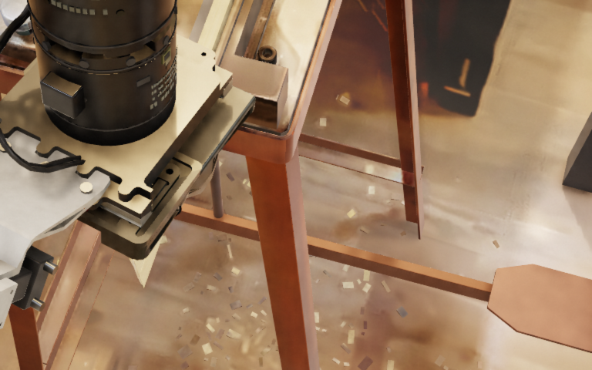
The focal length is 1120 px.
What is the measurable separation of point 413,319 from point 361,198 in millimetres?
213

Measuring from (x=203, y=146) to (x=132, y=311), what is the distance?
3.953 ft

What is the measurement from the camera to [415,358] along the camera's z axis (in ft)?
5.415

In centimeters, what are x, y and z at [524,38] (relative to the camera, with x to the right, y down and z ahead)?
(38.8, -24.8, 190.3)

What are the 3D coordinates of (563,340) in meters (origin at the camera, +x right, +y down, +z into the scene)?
(0.295, 0.171, 1.232)

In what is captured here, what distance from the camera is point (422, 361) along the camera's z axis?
64.91 inches

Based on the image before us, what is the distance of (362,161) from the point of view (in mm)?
1578

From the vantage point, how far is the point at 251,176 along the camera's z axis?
790 millimetres

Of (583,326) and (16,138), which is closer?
(16,138)

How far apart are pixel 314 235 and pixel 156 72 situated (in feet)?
4.250

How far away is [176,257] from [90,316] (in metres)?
0.156

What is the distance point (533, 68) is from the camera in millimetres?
1877

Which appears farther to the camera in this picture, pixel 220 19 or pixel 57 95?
pixel 220 19

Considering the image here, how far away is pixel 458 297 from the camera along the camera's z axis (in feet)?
5.556

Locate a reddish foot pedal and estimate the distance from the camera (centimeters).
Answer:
(560, 320), 124.3 centimeters

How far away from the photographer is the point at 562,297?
4.116ft

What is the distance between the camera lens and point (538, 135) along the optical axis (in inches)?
71.69

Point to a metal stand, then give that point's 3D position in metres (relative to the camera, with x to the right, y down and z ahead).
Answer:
(299, 33), at (0.002, -0.104, 0.767)

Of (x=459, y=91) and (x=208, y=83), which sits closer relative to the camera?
(x=208, y=83)
